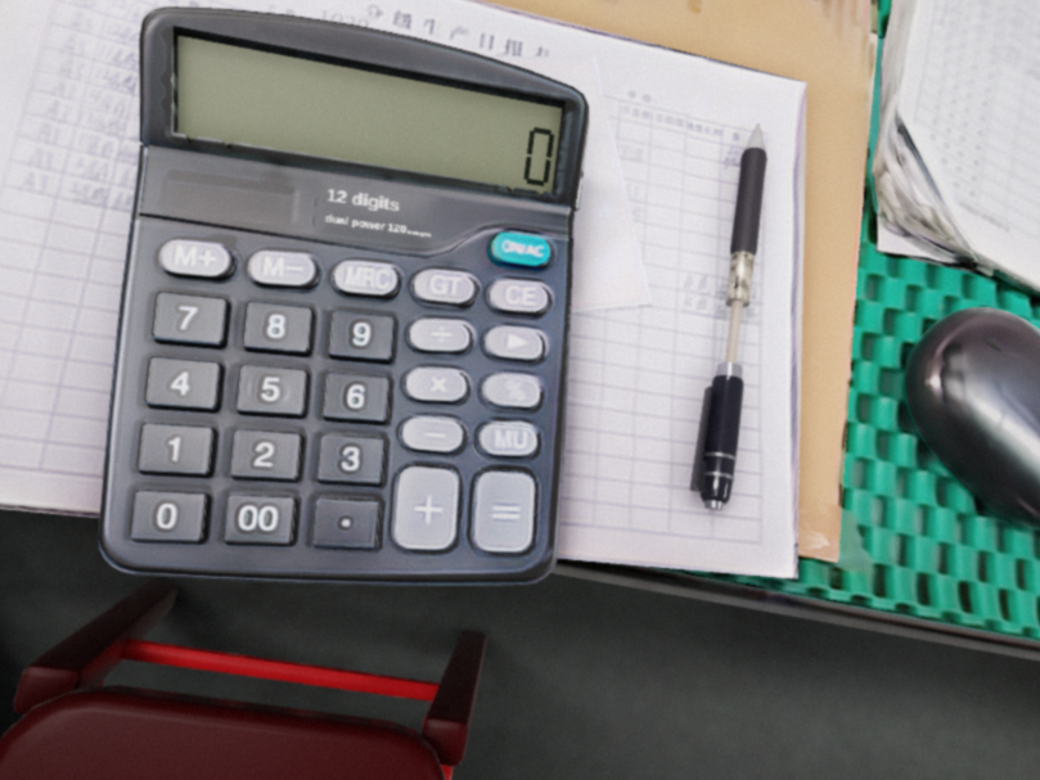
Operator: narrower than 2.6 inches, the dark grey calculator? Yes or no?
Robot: no
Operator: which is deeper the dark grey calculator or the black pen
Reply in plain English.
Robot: The black pen sits farther back.
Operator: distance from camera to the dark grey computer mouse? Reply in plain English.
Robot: It's about 10.5 inches away.
